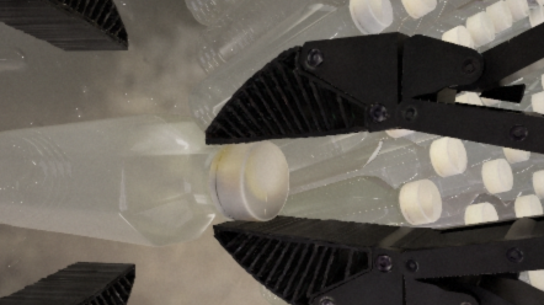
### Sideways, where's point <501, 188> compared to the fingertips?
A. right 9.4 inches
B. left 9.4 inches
A

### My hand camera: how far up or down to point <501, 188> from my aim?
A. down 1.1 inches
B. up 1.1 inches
A

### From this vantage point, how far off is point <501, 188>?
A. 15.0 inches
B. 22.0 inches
A

